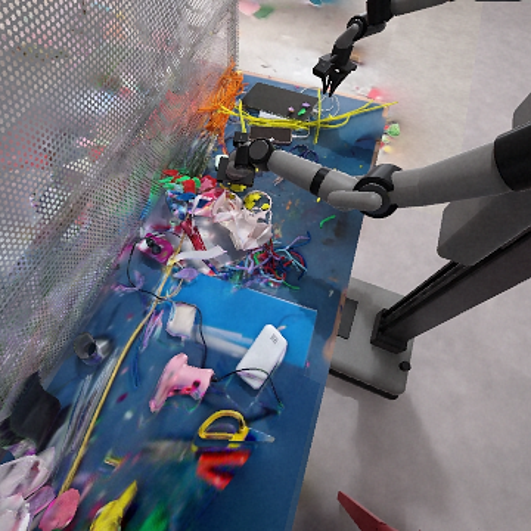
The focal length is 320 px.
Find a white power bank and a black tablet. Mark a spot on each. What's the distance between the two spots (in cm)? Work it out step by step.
White power bank: pixel (258, 350), depth ≈ 76.1 cm
Black tablet: pixel (266, 96), depth ≈ 120.4 cm
Gap across the image ≈ 83.3 cm
Depth gap = 120.4 - 76.1 = 44.3 cm
Distance = √(gap across the image² + depth gap²) = √(83.3² + 44.3²) = 94.3 cm
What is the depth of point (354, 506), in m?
1.189
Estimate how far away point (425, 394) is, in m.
1.532
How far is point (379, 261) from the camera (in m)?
1.859
